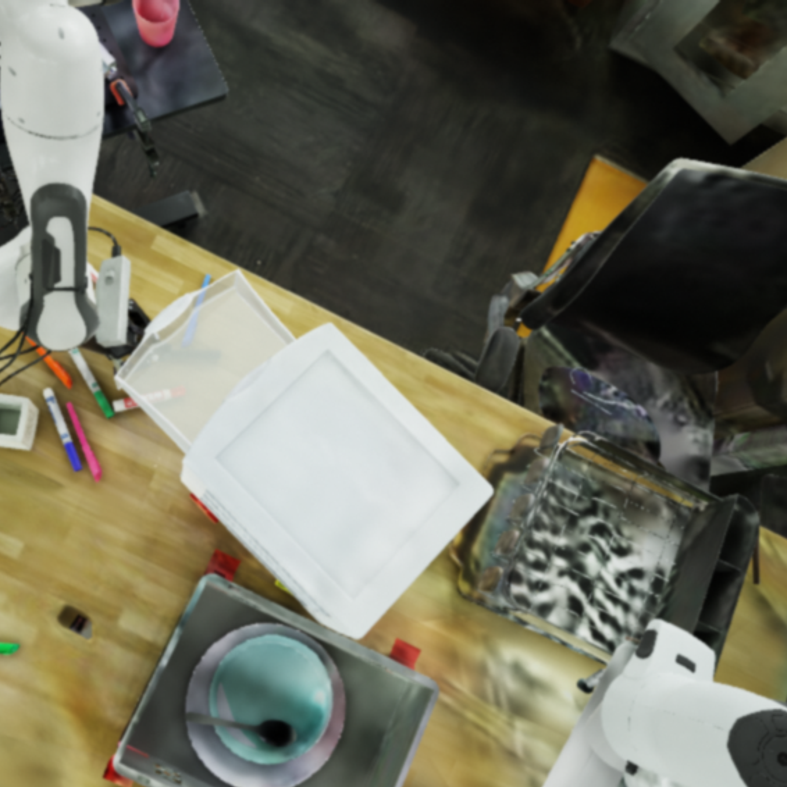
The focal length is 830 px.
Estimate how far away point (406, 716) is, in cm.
127.4
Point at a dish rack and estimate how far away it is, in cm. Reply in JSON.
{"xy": [491, 584], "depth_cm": 125.5}
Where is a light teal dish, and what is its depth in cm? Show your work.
Pixel: (248, 680)
Opposite edges: (271, 635), (271, 763)
Size in pixels = 763 - 635 = 128 px
Physical size ≈ 18.8 cm
Depth = focal length × physical size / size in pixels = 830 × 18.8 / 128 = 121.9 cm
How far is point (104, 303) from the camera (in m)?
1.192
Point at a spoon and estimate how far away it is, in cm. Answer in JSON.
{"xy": [285, 734], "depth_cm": 128.6}
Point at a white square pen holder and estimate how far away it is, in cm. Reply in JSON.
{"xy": [4, 417], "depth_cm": 131.5}
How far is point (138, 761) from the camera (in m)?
1.205
